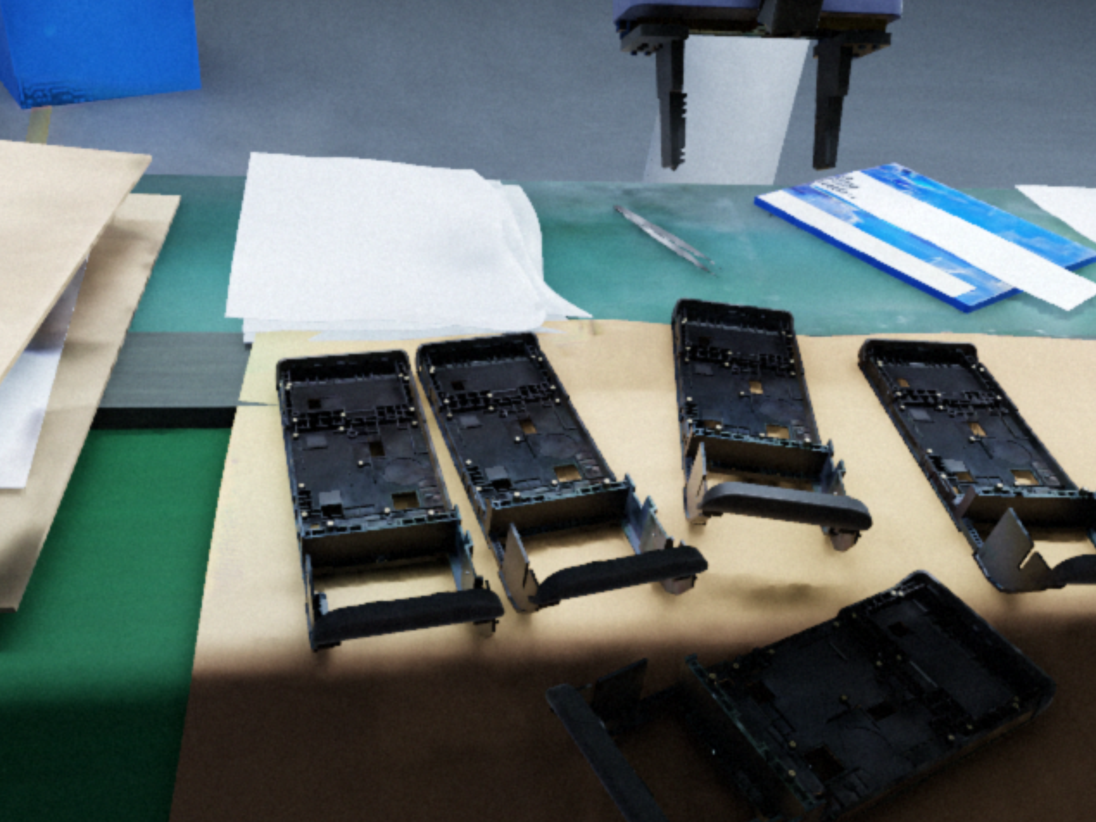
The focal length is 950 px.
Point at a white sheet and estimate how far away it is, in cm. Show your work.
Location: (380, 235)
Edges: (236, 235), (508, 250)
Size in the image = √((508 - 236)² + (250 - 235)²) = 272 px
True size ≈ 18.7 cm
Depth = focal length · true size / size in the image = 950 · 18.7 / 272 = 65.3 cm
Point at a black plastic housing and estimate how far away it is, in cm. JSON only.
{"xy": [855, 662], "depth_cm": 41.8}
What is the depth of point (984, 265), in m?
0.733
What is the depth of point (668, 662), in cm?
41.9
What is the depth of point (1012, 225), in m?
0.806
